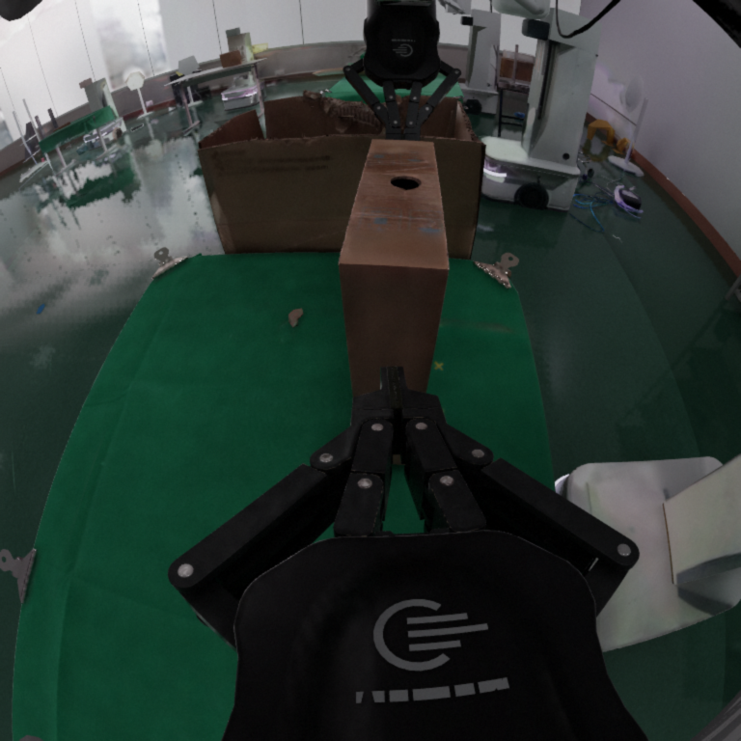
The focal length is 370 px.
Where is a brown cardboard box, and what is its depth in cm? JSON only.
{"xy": [401, 197], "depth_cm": 20.2}
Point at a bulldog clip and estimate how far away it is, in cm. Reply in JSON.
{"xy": [22, 569], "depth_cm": 25.9}
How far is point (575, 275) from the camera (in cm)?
165.8
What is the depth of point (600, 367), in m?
1.321
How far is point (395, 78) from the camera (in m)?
0.268
